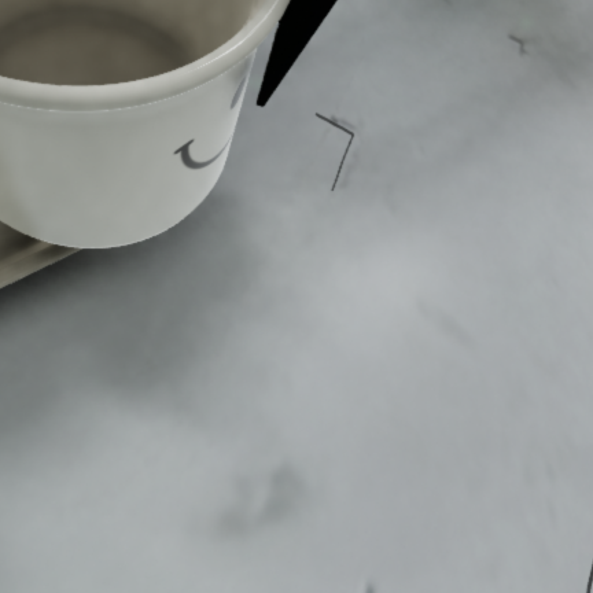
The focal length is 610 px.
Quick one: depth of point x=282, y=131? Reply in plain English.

The range from the camera to point x=282, y=131 is 20.9 centimeters.

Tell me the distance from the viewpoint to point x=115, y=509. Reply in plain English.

The scene depth at point x=115, y=509 is 15.6 centimeters.

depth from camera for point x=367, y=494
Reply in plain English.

The camera sees point x=367, y=494 at a depth of 17.3 centimeters.

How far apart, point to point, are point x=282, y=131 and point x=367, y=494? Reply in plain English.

The estimated distance from point x=367, y=494 to point x=282, y=131 is 12.0 centimeters.

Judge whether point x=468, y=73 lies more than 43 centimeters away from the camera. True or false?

False.

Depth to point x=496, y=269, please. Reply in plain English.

Point x=496, y=269 appears at a camera distance of 20.9 centimeters.

